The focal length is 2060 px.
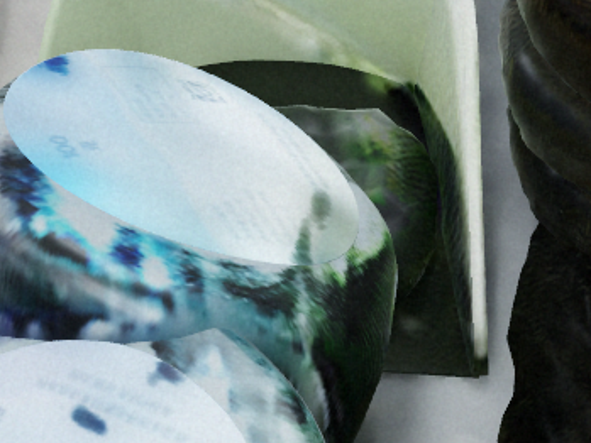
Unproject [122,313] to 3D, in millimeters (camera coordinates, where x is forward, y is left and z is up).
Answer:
(731, 61, -33)

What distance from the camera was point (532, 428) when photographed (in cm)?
87.1

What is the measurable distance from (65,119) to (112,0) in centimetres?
18.3

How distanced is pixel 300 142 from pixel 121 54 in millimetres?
85

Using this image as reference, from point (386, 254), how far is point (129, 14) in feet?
0.74

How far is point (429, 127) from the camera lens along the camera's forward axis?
0.98 meters

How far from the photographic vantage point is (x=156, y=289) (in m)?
0.73

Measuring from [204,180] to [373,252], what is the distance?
0.08 meters

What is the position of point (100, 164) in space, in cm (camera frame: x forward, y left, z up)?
(79.0, 7.5, 2.2)

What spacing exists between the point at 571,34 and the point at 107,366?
9.74 inches

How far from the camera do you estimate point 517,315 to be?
0.92 m

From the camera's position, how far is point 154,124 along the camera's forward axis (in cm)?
82.8

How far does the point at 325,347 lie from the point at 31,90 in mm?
167

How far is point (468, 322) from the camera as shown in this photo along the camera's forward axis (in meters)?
0.91

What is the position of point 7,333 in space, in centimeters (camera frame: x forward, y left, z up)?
(74.9, 10.4, -4.1)

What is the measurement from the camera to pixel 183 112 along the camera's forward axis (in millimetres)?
845

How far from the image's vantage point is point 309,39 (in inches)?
40.15

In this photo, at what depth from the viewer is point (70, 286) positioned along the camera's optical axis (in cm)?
73.4
